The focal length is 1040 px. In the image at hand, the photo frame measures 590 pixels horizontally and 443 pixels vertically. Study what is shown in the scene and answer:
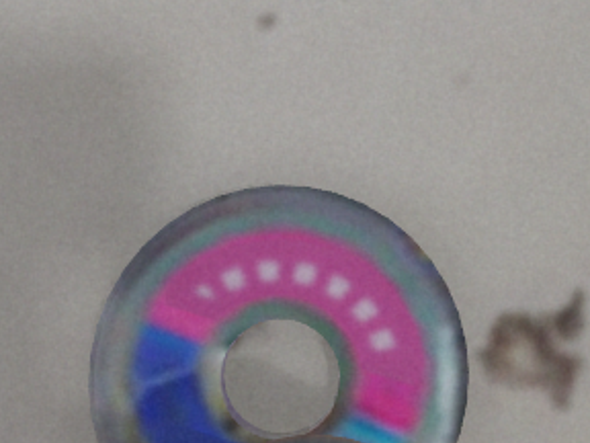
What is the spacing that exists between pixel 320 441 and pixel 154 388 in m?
0.050

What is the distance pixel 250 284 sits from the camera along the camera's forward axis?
156 mm

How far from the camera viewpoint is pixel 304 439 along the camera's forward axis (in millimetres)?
113

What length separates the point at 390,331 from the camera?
156 millimetres

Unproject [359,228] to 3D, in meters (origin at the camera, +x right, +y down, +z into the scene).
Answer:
(0.010, 0.001, 0.157)

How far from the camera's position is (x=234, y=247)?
157 millimetres

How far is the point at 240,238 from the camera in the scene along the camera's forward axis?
0.157 meters

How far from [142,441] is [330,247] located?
0.040 metres

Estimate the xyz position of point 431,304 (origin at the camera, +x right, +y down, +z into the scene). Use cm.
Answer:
(2.0, 1.2, 15.6)

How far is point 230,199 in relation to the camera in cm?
15.7

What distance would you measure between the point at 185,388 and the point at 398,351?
3.2cm

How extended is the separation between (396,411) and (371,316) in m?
0.015

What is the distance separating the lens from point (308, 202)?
0.157 metres

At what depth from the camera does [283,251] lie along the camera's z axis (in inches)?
6.17

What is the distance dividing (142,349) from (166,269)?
12 millimetres

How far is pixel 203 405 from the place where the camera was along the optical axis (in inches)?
6.12

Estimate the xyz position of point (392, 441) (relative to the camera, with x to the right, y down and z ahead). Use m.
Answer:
(0.015, 0.033, 0.155)
